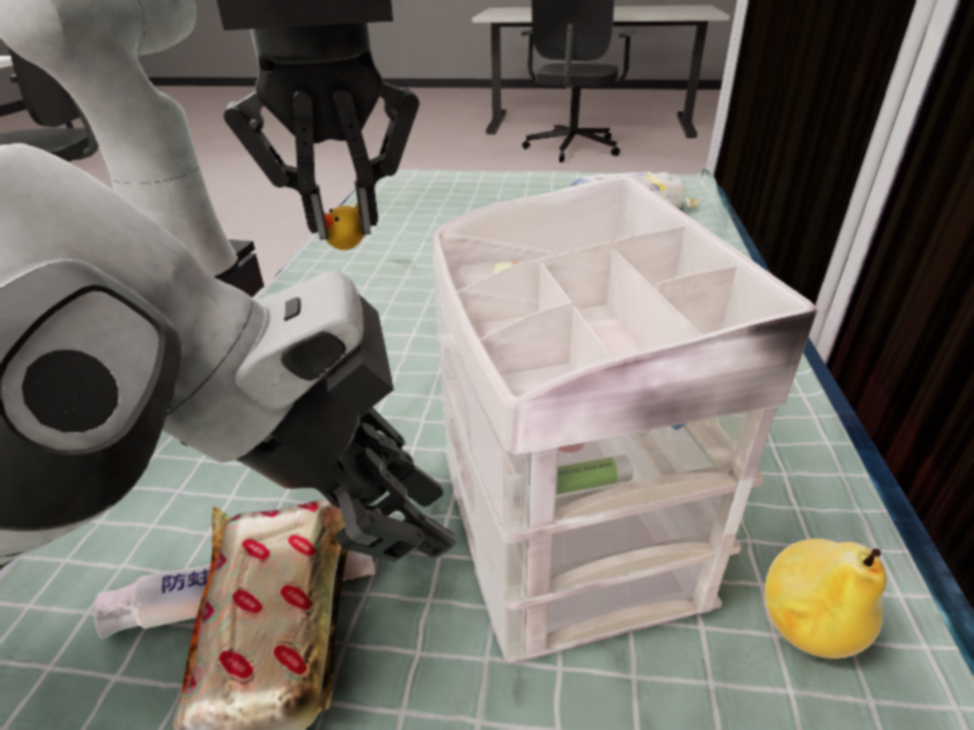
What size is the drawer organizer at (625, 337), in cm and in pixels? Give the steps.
Real size ≈ 32.1 cm
Edge pixels: (586, 182), (683, 618)
Size in pixels = √((683 - 586)² + (618 - 182)²) = 447 px
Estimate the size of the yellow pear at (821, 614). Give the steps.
Real size ≈ 7.2 cm
Edge pixels: (818, 656), (829, 541)
Size in pixels = √((829 - 818)² + (656 - 541)²) = 116 px
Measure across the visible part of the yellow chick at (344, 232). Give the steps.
Real size ≈ 3.3 cm
Edge pixels: (338, 206), (348, 249)
Size in pixels = √((348 - 338)² + (249 - 206)²) = 44 px
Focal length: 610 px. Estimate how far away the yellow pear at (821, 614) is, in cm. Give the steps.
Depth = focal length × real size / size in pixels = 610 × 7.2 / 116 = 37.9 cm
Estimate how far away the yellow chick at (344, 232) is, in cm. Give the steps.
Depth = focal length × real size / size in pixels = 610 × 3.3 / 44 = 45.8 cm
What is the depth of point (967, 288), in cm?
62.6
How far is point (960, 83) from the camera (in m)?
0.626
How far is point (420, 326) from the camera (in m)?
0.756
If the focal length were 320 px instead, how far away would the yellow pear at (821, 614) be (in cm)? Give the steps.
Depth = focal length × real size / size in pixels = 320 × 7.2 / 116 = 19.9 cm
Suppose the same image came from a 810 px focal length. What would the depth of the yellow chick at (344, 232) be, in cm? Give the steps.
Depth = focal length × real size / size in pixels = 810 × 3.3 / 44 = 60.8 cm
